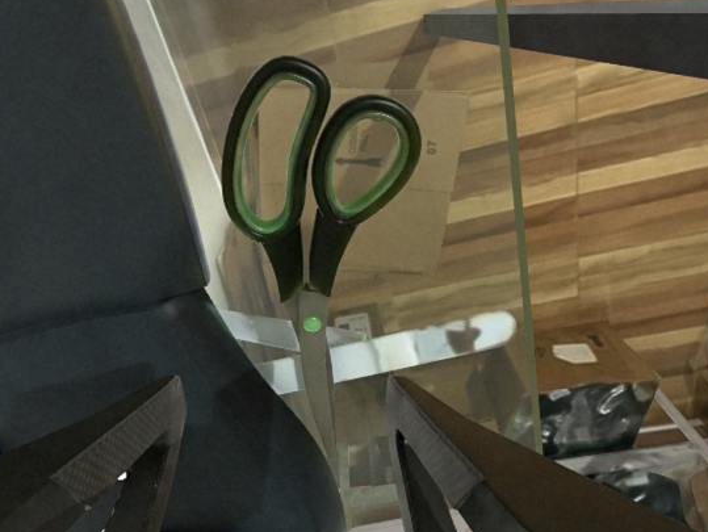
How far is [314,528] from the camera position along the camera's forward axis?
0.831ft

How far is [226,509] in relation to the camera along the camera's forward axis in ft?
0.79

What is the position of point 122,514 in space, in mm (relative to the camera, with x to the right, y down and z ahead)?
(-52, 54, 98)

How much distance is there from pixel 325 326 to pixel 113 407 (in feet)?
0.40

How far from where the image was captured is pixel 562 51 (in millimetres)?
477

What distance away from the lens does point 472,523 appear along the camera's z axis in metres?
0.07

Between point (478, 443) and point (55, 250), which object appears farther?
point (55, 250)

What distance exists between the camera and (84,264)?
0.17m

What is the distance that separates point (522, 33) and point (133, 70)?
21.60 inches

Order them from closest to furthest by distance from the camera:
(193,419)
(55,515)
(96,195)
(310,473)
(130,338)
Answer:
1. (55,515)
2. (96,195)
3. (130,338)
4. (193,419)
5. (310,473)

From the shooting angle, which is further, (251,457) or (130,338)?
(251,457)

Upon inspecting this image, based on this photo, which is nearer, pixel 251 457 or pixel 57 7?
pixel 57 7

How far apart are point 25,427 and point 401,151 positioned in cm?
21.4

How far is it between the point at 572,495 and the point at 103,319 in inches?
6.97

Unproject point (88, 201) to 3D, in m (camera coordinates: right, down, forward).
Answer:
(-0.101, -0.025, 0.157)

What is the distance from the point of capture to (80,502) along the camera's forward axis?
0.07m

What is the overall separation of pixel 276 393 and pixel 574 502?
0.18 metres

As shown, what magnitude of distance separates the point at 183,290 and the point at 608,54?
42.2 cm

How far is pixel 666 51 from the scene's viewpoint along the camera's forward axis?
344mm

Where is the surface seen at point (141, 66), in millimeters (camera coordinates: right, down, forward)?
(-72, -67, 136)

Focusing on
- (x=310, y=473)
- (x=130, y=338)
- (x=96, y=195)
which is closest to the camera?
(x=96, y=195)

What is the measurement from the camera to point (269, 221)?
18.0 cm

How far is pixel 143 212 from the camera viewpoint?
16.0 cm
